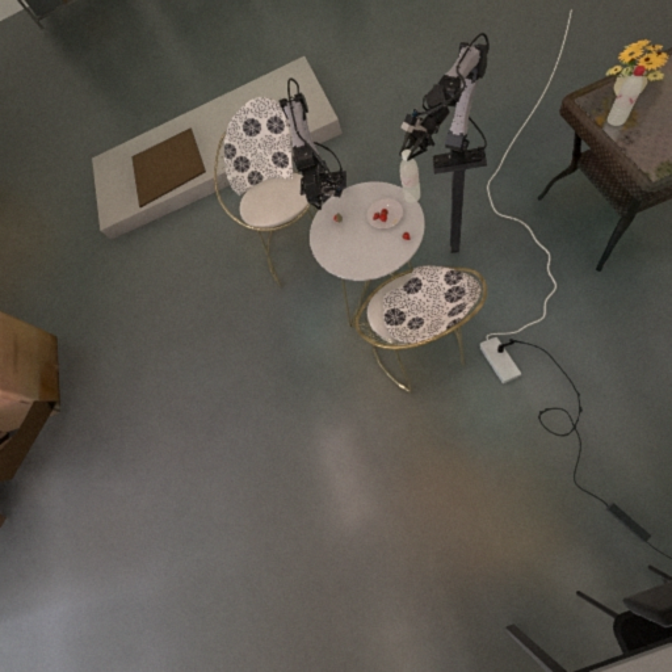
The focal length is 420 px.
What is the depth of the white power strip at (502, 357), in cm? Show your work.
Actual size ≈ 23.7 cm
Endpoints: (493, 337), (512, 379)
Apparent size = √((512 − 493)² + (379 − 337)²) = 46 px
Distance from the camera = focal length × actual size ÷ apparent size = 420 × 23.7 ÷ 46 = 216.4 cm
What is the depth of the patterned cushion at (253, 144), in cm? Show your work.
Actual size ≈ 34.3 cm
Endpoints: (224, 148), (289, 141)
Apparent size = √((289 − 224)² + (148 − 141)²) = 65 px
Distance from the camera = focal length × actual size ÷ apparent size = 420 × 34.3 ÷ 65 = 221.6 cm
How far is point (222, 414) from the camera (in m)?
2.403
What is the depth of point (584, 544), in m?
1.792
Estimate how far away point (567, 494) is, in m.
1.874
